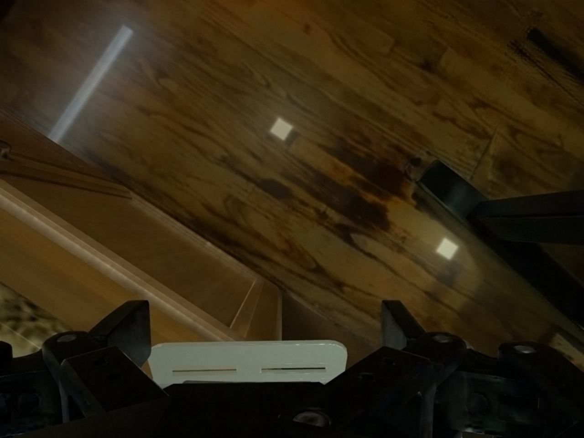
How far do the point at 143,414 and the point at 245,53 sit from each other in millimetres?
1156

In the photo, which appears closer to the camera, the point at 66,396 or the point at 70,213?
the point at 66,396

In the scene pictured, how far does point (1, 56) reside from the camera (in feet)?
3.560

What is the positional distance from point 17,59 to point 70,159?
0.398m

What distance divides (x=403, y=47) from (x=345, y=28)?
157 mm

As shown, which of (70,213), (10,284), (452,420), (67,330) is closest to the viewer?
(452,420)

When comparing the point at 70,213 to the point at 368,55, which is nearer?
the point at 70,213

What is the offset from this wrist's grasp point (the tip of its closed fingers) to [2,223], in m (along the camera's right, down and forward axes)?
(-0.219, -0.034, 0.165)

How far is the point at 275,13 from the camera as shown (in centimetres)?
110.3

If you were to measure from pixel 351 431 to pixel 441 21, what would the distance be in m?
1.241

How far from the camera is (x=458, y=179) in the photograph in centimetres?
101.3

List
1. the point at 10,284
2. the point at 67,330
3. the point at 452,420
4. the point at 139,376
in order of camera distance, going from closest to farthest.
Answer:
the point at 139,376 < the point at 452,420 < the point at 67,330 < the point at 10,284

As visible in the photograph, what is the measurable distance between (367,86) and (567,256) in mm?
681

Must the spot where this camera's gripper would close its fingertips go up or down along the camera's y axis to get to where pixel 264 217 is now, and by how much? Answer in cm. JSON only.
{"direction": "up", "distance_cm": 4.2}

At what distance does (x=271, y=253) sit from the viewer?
1.088 m

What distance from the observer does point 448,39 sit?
3.647 feet

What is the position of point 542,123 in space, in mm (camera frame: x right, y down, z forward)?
(655, -249, 1112)

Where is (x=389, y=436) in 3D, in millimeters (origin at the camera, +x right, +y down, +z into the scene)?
(17, 38, 75)

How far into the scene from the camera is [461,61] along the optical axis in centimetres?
111.1

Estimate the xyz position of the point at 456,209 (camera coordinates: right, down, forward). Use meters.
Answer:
(0.392, -0.022, 1.011)

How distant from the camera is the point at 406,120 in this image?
110.4 cm

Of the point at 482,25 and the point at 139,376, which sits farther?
the point at 482,25

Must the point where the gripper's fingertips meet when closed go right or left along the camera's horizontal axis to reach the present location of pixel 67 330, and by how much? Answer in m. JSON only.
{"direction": "left", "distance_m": 0.093}

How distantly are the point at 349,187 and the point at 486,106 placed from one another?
41.8cm

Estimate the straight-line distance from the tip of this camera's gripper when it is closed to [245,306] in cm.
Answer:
43.5

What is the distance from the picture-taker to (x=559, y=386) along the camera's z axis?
8.7cm

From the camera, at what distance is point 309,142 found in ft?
3.600
